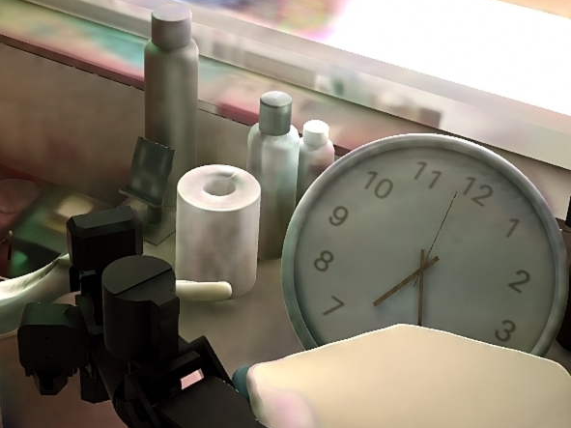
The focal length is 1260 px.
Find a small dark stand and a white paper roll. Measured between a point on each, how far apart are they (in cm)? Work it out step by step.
Small dark stand: at (152, 154), depth ≈ 159.2 cm
White paper roll: at (211, 221), depth ≈ 145.2 cm
Offset in the image plane ≈ 10.0 cm
Depth offset = 159.2 - 145.2 = 14.0 cm
Distance = √(offset in the image plane² + depth offset²) = √(10.0² + 14.0²) = 17.2 cm
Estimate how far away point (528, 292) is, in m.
1.35
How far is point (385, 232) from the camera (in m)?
1.40
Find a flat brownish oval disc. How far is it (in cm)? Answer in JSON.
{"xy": [0, 197], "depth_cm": 184.4}
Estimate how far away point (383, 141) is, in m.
1.43
